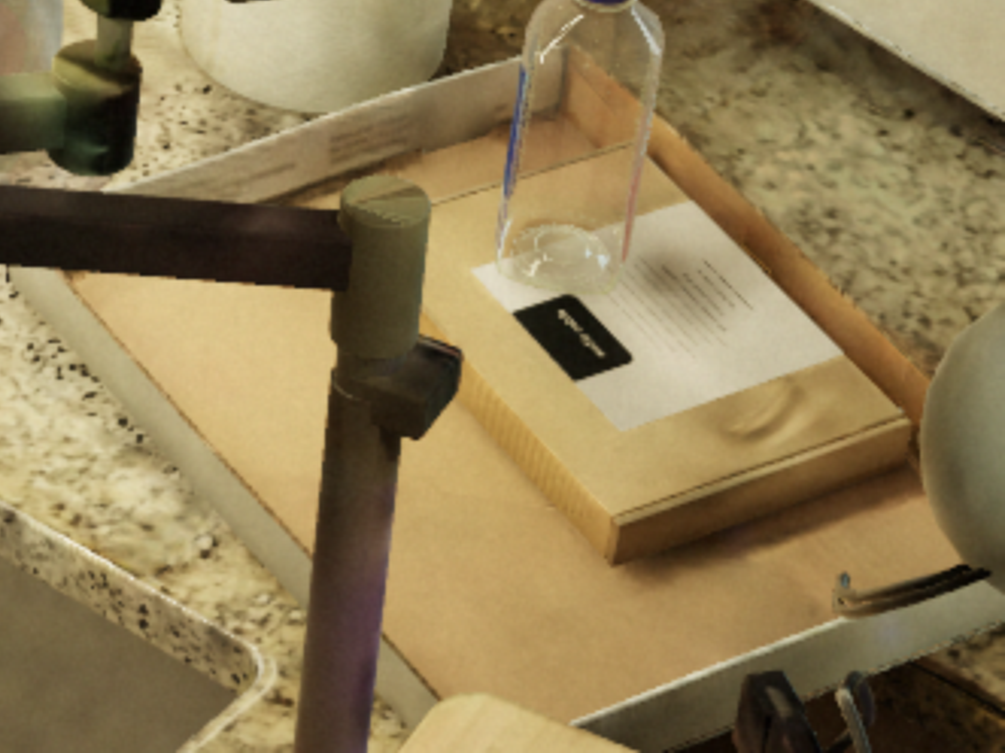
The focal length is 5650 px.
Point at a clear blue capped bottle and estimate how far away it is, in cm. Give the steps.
Pixel: (617, 59)
Opposite edges: (510, 127), (646, 148)
Apparent size = sqrt((646 - 510)^2 + (148 - 127)^2) = 138 px
Physical size ≈ 6.3 cm
Distance = focal length * physical size / apparent size = 5650 * 6.3 / 138 = 257.9 cm
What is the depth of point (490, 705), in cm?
230.9
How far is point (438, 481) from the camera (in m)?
2.56
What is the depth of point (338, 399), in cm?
193.7
